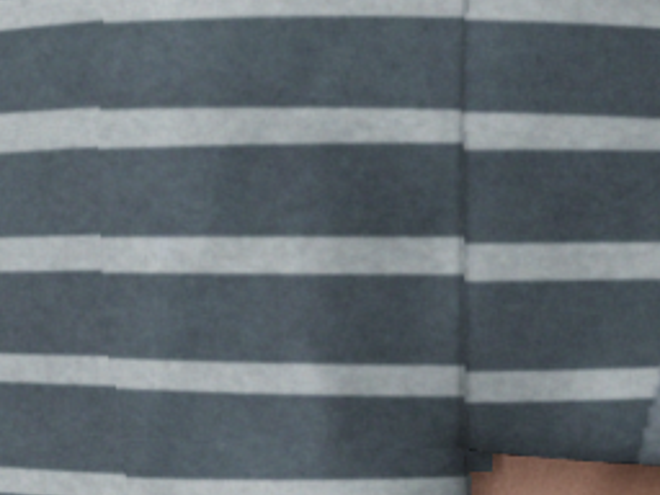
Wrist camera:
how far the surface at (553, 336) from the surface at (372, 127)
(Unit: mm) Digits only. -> 55
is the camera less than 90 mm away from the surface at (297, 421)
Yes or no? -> No.
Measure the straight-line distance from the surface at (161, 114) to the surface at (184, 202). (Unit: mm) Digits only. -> 19
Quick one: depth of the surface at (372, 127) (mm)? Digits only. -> 161
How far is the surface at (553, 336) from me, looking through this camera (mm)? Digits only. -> 159
